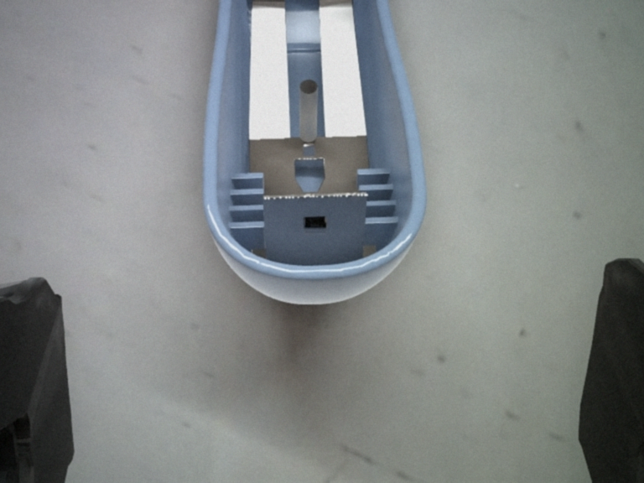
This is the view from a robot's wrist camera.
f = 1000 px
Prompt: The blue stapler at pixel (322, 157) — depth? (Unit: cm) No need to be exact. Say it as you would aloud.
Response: fourteen centimetres

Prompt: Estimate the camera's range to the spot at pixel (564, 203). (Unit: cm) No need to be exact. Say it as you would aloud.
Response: sixteen centimetres

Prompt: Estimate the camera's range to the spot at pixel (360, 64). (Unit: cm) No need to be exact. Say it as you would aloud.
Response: fifteen centimetres

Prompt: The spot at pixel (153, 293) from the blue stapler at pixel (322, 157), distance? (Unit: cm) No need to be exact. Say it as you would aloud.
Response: four centimetres

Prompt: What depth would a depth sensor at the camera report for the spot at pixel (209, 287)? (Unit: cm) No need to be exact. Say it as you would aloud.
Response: sixteen centimetres

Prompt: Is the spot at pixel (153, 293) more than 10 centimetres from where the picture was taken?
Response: yes

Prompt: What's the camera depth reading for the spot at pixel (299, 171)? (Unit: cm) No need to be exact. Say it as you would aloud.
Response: fourteen centimetres

